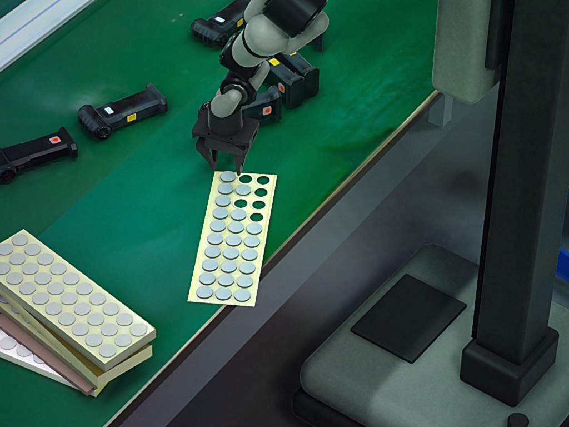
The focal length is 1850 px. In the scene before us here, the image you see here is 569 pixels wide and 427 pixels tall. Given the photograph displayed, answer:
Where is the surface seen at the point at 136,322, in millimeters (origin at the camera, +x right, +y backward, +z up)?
(-227, -2836, -167)

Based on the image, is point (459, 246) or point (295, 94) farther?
point (459, 246)

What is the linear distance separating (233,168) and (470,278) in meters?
0.74

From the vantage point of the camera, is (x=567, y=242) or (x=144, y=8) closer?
(x=144, y=8)

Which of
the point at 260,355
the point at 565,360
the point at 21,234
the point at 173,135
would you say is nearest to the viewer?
the point at 21,234

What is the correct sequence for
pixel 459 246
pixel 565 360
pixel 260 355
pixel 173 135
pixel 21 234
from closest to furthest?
pixel 21 234
pixel 173 135
pixel 565 360
pixel 260 355
pixel 459 246

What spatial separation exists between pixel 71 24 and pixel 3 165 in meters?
0.47

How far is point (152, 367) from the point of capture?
2.87m

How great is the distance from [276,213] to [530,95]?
471 millimetres

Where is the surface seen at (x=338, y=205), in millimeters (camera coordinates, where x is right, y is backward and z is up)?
(123, -4224, 18)

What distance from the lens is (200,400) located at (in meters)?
3.78

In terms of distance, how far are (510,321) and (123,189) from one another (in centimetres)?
77.0

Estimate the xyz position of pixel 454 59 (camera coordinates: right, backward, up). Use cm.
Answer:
(28.3, -307.5, 25.6)

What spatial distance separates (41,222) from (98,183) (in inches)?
5.26

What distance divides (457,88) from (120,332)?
728 mm

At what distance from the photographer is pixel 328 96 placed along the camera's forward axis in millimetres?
3373

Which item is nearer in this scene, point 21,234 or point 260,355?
point 21,234

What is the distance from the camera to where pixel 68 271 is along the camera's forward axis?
291.8 centimetres

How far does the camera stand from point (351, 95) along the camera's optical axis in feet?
11.07

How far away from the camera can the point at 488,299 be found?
11.197ft

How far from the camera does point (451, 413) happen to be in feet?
11.45

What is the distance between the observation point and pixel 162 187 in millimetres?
3185

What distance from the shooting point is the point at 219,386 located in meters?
3.81
